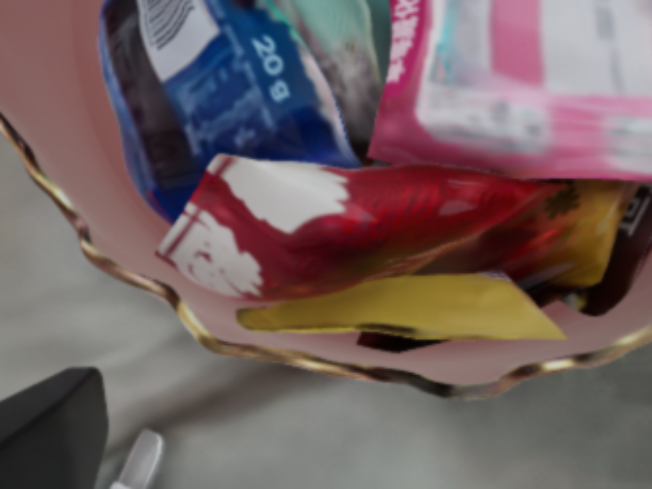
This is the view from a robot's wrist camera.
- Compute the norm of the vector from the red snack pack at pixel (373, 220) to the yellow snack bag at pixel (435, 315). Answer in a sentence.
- The direct distance between the red snack pack at pixel (373, 220) and the yellow snack bag at pixel (435, 315) works out to 3.0 centimeters.
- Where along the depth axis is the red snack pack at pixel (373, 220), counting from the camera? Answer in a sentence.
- From where the picture was taken, the red snack pack at pixel (373, 220) is about 17.3 centimeters away.
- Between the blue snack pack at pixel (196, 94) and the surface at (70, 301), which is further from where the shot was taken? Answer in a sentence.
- Looking at the surface at (70, 301) and the blue snack pack at pixel (196, 94), the one further back is the surface at (70, 301).
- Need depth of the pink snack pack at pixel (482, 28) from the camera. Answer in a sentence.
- The range from the camera to the pink snack pack at pixel (482, 28) is 18.9 centimeters.
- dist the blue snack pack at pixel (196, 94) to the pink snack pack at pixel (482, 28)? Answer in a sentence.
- Going straight from the blue snack pack at pixel (196, 94) to the pink snack pack at pixel (482, 28) covers 7.4 centimeters.
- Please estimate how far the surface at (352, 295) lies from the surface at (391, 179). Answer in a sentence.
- The surface at (391, 179) lies at a distance from the surface at (352, 295) of about 3.6 centimeters.
